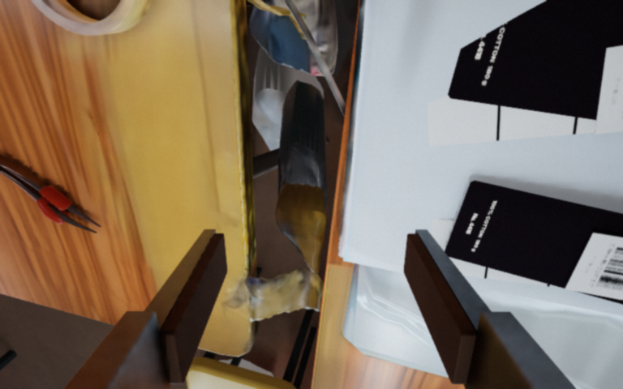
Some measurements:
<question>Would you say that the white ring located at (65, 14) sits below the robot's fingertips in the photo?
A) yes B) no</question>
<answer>B)</answer>
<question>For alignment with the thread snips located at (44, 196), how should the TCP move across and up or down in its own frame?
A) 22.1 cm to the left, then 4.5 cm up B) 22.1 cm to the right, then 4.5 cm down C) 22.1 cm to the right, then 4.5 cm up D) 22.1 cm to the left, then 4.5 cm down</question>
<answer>D)</answer>
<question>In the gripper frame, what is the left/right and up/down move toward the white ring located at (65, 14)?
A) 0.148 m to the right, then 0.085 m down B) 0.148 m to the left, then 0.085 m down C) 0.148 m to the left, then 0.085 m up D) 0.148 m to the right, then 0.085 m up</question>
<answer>C)</answer>
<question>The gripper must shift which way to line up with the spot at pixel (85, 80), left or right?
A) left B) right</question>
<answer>A)</answer>
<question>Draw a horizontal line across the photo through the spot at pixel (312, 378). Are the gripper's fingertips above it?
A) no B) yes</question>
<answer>B)</answer>
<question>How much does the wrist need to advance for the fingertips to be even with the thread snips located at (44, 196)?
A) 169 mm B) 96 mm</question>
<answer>A)</answer>
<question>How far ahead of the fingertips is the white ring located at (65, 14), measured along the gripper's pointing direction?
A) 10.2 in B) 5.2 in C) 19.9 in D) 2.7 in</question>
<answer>B)</answer>
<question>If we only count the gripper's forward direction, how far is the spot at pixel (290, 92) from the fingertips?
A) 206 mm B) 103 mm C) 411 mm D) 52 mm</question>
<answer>C)</answer>
